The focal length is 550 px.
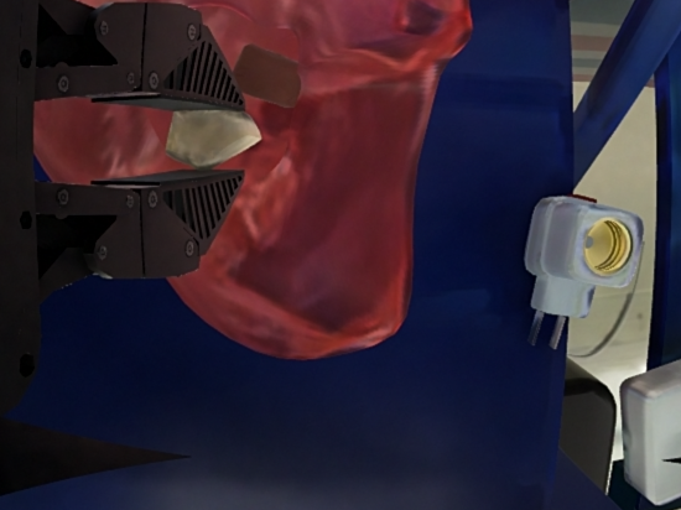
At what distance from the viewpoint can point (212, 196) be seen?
182mm

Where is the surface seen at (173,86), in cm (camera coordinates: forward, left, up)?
(14.7, 4.9, 4.7)

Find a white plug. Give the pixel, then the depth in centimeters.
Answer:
(582,260), 22.3 centimeters

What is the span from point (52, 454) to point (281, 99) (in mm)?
232

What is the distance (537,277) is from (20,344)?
23.9 cm

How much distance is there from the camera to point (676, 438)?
0.247m

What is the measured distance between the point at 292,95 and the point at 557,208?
13.3cm

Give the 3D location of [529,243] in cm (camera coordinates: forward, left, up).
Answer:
(25.9, -9.3, 0.5)

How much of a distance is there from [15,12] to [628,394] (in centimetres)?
31.0

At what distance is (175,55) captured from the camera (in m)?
0.145

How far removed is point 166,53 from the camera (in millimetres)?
140

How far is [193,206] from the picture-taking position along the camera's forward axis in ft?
0.546

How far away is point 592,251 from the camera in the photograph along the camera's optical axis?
24.5cm

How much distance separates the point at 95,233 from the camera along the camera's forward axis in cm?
12.0

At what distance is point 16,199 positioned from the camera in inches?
2.85
